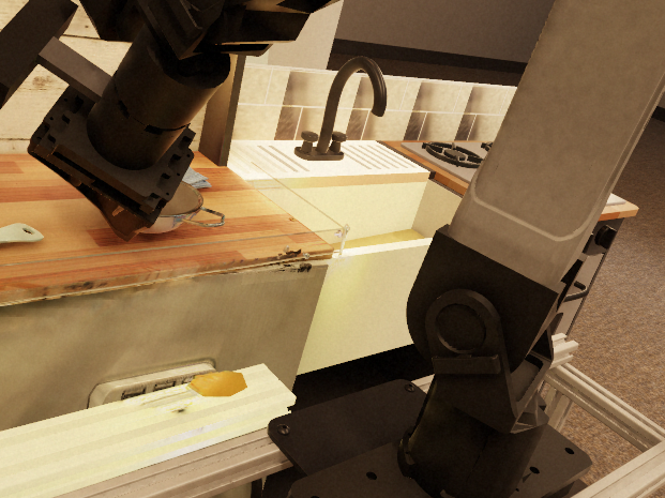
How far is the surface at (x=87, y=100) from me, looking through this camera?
48.3 cm
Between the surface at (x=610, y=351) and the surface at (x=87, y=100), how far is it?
165.6 cm
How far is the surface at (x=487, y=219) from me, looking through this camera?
32.5 cm
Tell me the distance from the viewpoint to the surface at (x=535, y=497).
40.4 cm
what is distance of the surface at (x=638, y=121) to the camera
30.0 cm
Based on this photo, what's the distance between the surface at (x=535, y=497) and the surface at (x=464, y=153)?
76.6 cm
